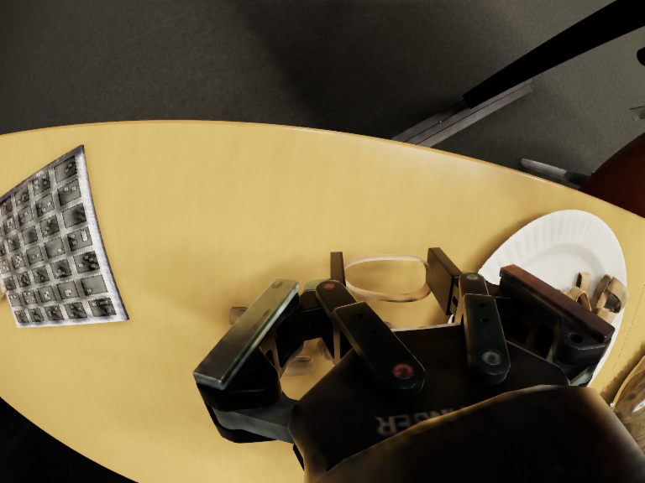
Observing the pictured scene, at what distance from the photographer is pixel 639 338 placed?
21.1 cm

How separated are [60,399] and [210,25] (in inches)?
44.64

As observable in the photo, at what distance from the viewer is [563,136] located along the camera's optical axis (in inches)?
33.62

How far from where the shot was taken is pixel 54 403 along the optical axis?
0.248 metres

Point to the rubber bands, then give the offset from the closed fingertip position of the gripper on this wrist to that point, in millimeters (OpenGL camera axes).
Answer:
(368, 294), offset (-10, -17, 3)

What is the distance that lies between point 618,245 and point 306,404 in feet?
0.968

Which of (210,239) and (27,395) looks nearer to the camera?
(210,239)

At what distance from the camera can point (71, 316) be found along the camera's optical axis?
212mm

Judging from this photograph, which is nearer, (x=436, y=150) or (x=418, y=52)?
(x=436, y=150)

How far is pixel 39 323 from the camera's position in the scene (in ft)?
0.711

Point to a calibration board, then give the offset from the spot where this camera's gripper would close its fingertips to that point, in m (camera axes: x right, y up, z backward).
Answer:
[42, 254], offset (-0.310, 0.000, -0.032)

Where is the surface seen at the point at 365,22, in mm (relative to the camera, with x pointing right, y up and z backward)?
(146, 739, -810)

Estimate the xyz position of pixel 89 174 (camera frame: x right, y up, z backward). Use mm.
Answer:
(-193, 55, -190)

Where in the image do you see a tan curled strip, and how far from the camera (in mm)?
(595,303), 197 mm

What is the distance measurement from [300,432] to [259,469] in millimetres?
273

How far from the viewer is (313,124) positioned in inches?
34.86

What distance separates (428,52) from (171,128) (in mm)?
969

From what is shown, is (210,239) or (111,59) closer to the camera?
(210,239)

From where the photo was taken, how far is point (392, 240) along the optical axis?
195 millimetres

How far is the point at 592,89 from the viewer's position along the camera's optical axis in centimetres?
80.0
